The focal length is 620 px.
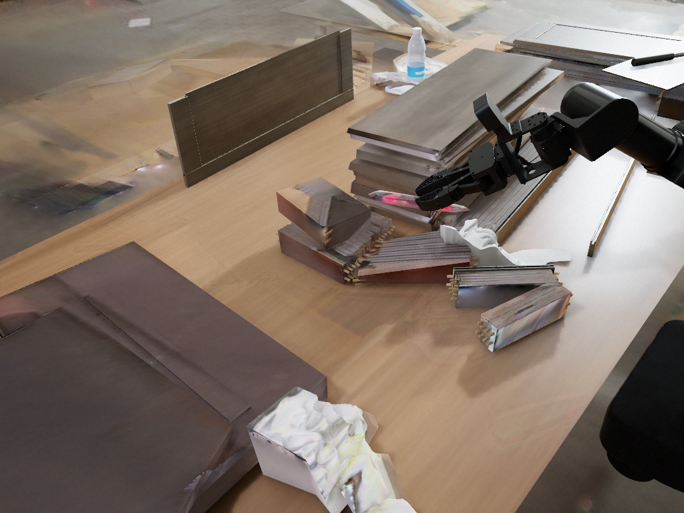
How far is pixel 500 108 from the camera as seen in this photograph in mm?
1543

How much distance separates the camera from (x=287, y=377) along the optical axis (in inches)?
41.89

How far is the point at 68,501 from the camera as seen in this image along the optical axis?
0.87m

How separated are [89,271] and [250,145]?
2.286 ft

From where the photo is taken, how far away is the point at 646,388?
1864mm

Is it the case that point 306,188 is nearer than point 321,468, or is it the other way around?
point 321,468

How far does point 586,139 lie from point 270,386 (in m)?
0.66

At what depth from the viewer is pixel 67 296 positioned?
1290 millimetres

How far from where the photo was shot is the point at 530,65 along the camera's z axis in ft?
5.61

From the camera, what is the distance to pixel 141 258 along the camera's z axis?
54.69 inches

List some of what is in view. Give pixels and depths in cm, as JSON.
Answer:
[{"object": "crumpled rags", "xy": [349, 475], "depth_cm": 88.5}, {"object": "grey planks", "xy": [432, 260], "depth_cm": 130.8}]

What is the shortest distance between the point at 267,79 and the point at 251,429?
123.4 centimetres

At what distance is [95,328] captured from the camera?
46.38 inches

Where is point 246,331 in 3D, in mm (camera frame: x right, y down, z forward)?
(-180, 142, 1166)

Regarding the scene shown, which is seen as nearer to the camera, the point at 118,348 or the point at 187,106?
the point at 118,348

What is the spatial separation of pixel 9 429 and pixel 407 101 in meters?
1.10

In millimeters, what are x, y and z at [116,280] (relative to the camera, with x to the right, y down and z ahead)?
(-484, 52, 1325)

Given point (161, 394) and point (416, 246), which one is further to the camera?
point (416, 246)
